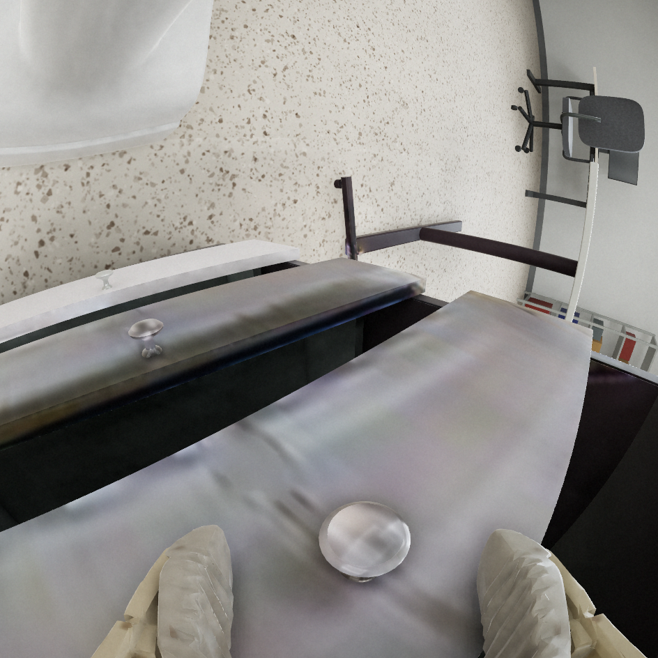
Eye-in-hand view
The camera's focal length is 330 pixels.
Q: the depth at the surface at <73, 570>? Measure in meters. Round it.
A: Seen from the camera, the surface at <73, 570> lies at a depth of 0.07 meters.
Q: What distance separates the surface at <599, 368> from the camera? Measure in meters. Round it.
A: From the lens, the surface at <599, 368> is about 0.23 meters away.
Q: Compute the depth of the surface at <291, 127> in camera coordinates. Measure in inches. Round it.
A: From the lens, the surface at <291, 127> is about 30 inches away.
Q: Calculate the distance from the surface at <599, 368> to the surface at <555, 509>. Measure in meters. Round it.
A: In the real scene, the surface at <599, 368> and the surface at <555, 509> are separated by 0.20 meters, point to point.
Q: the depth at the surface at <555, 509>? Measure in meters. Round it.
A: Looking through the camera, the surface at <555, 509> is about 0.29 meters away.
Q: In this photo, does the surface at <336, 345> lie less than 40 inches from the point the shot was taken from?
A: yes
